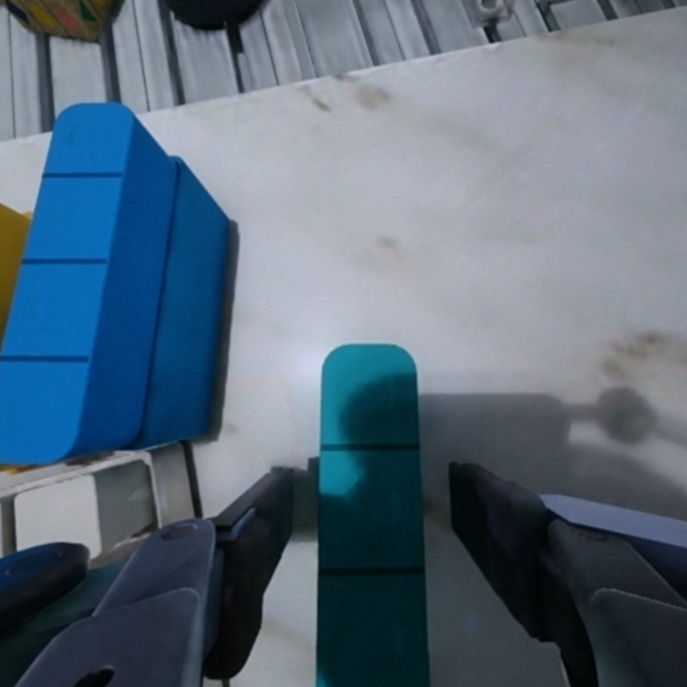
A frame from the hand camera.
estimated depth of the long blue building block at (109, 218): 3 inches
camera-to-surface at (324, 592) distance: 2 inches
nearer of the surface at (157, 75) and the surface at (362, 617): the surface at (362, 617)
the surface at (220, 55) camera depth: 8 inches
